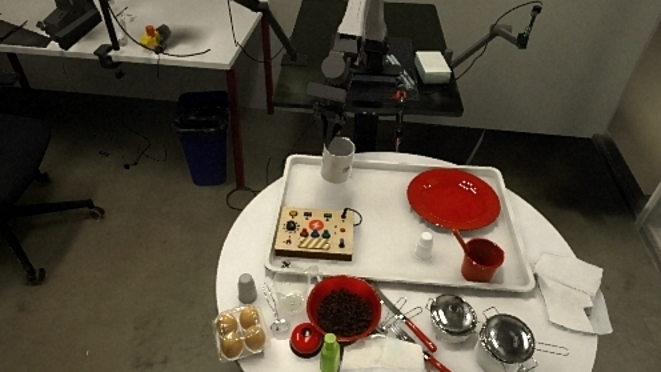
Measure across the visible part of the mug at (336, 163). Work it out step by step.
True span ≈ 12.4 cm
Opposite edges: (334, 183), (341, 137)
Span in pixels = √((341 − 334)² + (183 − 137)²) = 47 px
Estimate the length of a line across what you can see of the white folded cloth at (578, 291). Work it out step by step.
True span ≈ 13.1 cm
Opposite edges: (543, 297), (599, 288)
Span in pixels = √((599 − 543)² + (297 − 288)²) = 57 px
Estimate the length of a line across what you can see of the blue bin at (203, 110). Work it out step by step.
True span ≈ 49.9 cm
Opposite edges: (199, 92), (199, 186)
Span in pixels = 186 − 92 = 94 px
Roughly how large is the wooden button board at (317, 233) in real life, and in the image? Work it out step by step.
True span ≈ 19.1 cm
Opposite edges: (278, 231), (353, 236)
Span in pixels = √((353 − 278)² + (236 − 231)²) = 75 px
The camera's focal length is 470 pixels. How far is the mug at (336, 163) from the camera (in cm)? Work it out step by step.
Depth = focal length × true span / span in pixels = 470 × 12.4 / 47 = 124.0 cm
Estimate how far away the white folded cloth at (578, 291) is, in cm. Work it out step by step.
Depth = focal length × true span / span in pixels = 470 × 13.1 / 57 = 108.0 cm
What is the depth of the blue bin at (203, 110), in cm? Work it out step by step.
Depth = focal length × true span / span in pixels = 470 × 49.9 / 94 = 249.5 cm
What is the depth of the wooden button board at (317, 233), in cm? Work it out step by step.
Depth = focal length × true span / span in pixels = 470 × 19.1 / 75 = 119.7 cm
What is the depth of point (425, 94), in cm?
148.5
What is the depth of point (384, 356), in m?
0.963
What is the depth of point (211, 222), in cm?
229.0
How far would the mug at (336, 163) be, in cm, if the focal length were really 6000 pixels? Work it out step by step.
Depth = focal length × true span / span in pixels = 6000 × 12.4 / 47 = 1583.0 cm
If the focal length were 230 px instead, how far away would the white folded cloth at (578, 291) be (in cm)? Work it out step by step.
Depth = focal length × true span / span in pixels = 230 × 13.1 / 57 = 52.9 cm
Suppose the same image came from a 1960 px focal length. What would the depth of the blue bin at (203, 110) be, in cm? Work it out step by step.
Depth = focal length × true span / span in pixels = 1960 × 49.9 / 94 = 1040.5 cm
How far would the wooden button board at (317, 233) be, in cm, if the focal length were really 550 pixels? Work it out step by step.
Depth = focal length × true span / span in pixels = 550 × 19.1 / 75 = 140.1 cm
